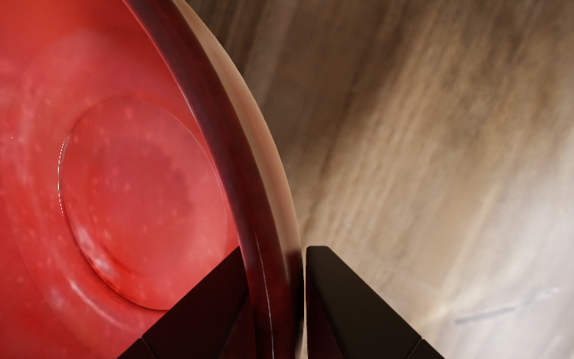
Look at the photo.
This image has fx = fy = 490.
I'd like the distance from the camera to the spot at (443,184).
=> Estimated at 17.7 cm.
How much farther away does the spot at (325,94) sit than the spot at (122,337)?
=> 2.6 cm farther.
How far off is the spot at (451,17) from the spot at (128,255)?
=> Straight line: 13.1 cm.
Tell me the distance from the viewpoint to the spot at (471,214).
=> It's about 17.5 cm away.
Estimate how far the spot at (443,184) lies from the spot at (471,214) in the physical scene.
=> Best guess: 1.4 cm.
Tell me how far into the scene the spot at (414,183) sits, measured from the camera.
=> Estimated at 18.2 cm.
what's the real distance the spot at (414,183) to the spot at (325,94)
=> Roughly 4.7 cm.
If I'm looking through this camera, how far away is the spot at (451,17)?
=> I'd estimate 16.4 cm.
